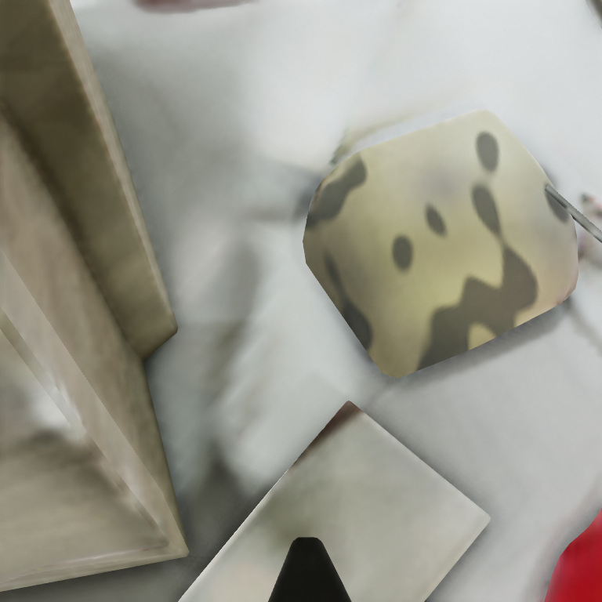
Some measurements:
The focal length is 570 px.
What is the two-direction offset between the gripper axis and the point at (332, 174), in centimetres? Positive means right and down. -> 1.0, -5.4
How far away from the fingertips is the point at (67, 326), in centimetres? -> 5.9
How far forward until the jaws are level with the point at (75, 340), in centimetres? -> 0.8
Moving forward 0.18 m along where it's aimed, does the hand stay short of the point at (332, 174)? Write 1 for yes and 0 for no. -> 0
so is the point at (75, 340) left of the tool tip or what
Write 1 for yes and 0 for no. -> 1
